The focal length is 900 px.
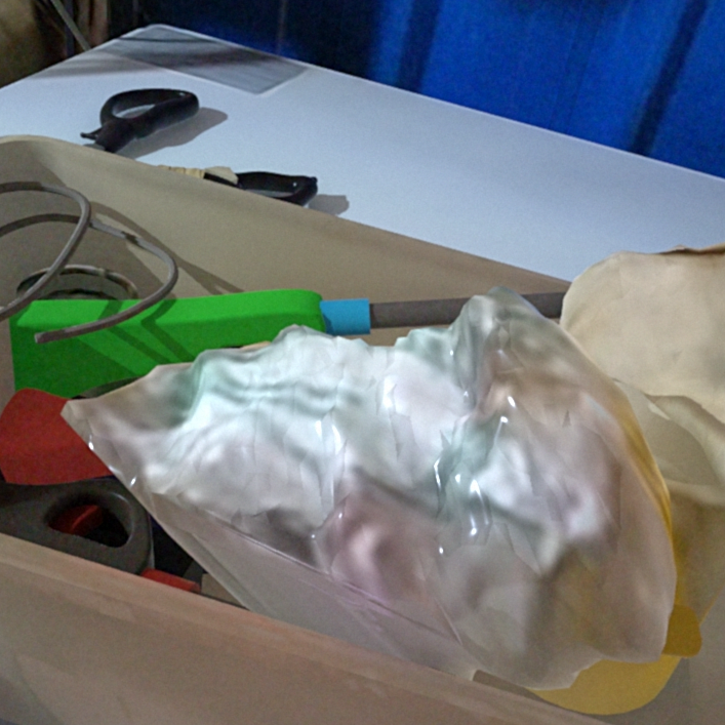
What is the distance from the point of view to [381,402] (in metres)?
0.190

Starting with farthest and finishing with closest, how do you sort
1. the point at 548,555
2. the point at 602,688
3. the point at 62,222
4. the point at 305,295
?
1. the point at 62,222
2. the point at 305,295
3. the point at 602,688
4. the point at 548,555

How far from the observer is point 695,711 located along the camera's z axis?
0.272 m

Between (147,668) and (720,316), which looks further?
(720,316)

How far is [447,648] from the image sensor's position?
186 millimetres

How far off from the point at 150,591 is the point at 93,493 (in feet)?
0.208

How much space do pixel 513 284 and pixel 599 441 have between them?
6.27 inches

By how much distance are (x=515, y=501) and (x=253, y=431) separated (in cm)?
5.7

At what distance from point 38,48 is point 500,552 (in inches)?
30.73

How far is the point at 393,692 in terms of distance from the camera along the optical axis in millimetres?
172

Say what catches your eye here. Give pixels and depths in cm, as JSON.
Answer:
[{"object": "crumpled plastic bag", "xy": [239, 455], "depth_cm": 18.8}, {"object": "cream rag", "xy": [700, 331], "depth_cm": 24.5}, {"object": "black handled scissors", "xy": [188, 107], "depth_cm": 61.1}, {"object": "cable", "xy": [114, 321], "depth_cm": 28.9}]

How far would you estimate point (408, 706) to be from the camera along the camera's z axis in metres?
0.173

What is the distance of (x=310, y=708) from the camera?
7.66 inches

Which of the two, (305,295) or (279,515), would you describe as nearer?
(279,515)

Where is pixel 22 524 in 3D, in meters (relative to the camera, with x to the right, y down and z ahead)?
(-0.083, 0.040, 0.223)

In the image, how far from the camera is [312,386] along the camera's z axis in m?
0.196

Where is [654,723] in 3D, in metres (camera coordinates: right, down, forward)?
(0.092, 0.113, 0.273)

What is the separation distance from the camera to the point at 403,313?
30.2 cm
